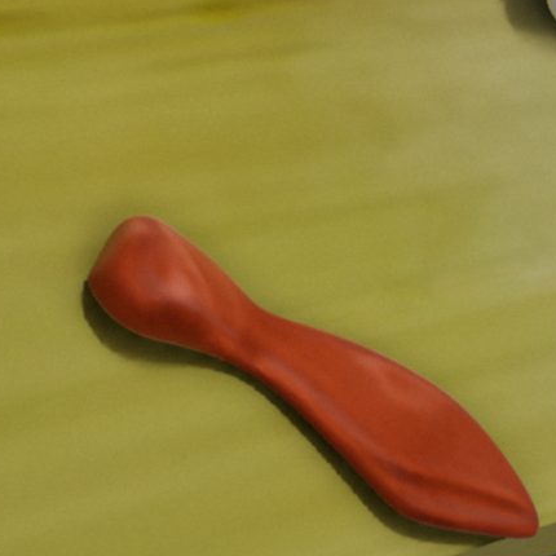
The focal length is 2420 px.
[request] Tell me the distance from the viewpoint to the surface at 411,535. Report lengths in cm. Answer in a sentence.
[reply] Along the camera's viewing axis, the surface at 411,535 is 42.1cm out.
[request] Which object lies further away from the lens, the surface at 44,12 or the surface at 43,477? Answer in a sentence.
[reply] Between the surface at 44,12 and the surface at 43,477, the greater distance from the camera belongs to the surface at 44,12.
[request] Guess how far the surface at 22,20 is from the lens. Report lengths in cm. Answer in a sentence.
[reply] Looking through the camera, the surface at 22,20 is about 44.8cm away.
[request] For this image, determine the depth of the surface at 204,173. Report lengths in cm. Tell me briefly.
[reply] The surface at 204,173 lies at roughly 44.8cm from the camera.
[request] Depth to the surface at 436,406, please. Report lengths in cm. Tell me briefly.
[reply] The camera depth at the surface at 436,406 is 43.2cm.
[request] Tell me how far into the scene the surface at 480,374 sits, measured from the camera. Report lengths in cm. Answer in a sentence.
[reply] The range from the camera to the surface at 480,374 is 45.2cm.
